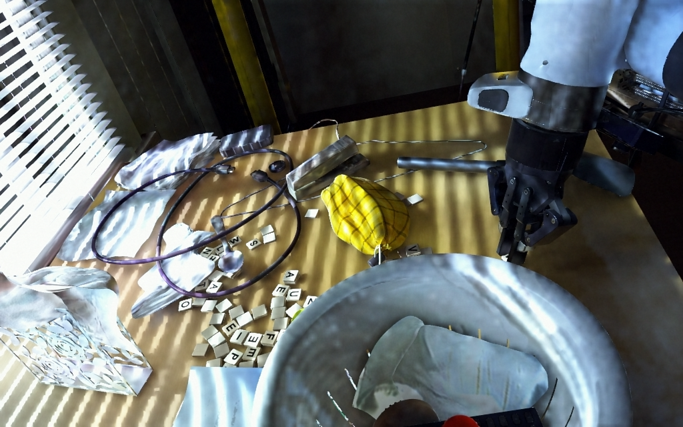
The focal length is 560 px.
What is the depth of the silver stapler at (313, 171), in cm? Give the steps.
Real size ≈ 13.0 cm
Edge pixels: (287, 184), (358, 149)
Apparent size = √((358 − 287)² + (184 − 149)²) = 79 px
Distance = focal length × real size ÷ apparent size = 560 × 13.0 ÷ 79 = 92.2 cm
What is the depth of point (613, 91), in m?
0.96
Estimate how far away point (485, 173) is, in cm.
85.0
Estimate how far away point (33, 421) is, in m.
0.68
